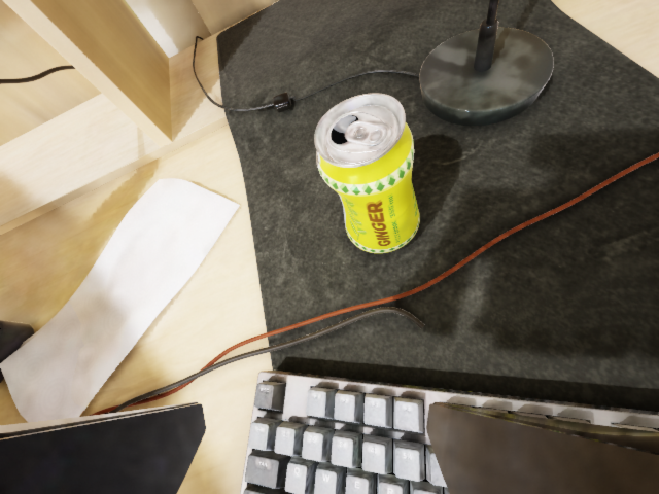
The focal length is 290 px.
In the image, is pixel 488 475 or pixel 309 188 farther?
pixel 309 188

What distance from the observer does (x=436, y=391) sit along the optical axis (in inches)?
7.18

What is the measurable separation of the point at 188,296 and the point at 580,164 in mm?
382

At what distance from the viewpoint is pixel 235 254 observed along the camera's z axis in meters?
0.31

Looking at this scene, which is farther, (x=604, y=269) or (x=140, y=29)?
(x=140, y=29)

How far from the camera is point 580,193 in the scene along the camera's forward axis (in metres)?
0.23

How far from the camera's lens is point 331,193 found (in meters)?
0.30

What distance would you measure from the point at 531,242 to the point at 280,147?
0.914 feet

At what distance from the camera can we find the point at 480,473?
0.07 m

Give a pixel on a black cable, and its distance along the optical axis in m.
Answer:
(1,80), 0.333 m

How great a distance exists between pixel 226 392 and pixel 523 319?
242mm

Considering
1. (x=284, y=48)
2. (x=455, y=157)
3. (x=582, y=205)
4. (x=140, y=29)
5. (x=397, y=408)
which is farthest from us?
(x=140, y=29)

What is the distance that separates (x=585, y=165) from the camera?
0.24 m

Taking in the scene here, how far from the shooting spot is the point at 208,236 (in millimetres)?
325

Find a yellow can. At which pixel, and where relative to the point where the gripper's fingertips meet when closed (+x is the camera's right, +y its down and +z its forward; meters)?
(375, 164), offset (0.030, -0.102, 0.064)

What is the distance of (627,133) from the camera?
245 millimetres

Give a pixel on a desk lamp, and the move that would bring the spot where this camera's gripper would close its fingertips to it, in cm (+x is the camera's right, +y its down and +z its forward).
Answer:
(496,65), offset (16.9, -23.4, 18.8)

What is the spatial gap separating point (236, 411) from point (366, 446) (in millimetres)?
121

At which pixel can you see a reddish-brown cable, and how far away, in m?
(462, 262), 0.233 m

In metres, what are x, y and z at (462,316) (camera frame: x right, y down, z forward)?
(0.101, 0.053, 0.220)

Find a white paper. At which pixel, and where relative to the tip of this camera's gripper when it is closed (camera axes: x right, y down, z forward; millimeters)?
(78, 371), offset (-253, 71, 202)

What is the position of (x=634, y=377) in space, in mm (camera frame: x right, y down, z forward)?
(189, 80, 179)
